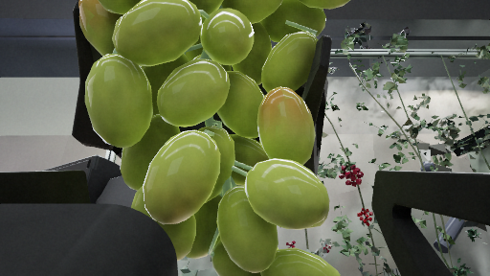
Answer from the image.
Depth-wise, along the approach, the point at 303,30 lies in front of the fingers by 0.03 m.
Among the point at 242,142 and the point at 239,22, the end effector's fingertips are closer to the point at 242,142.
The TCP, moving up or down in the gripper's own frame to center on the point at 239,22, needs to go 0.06 m up.
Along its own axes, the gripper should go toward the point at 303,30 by 0.03 m right and 0.05 m up.
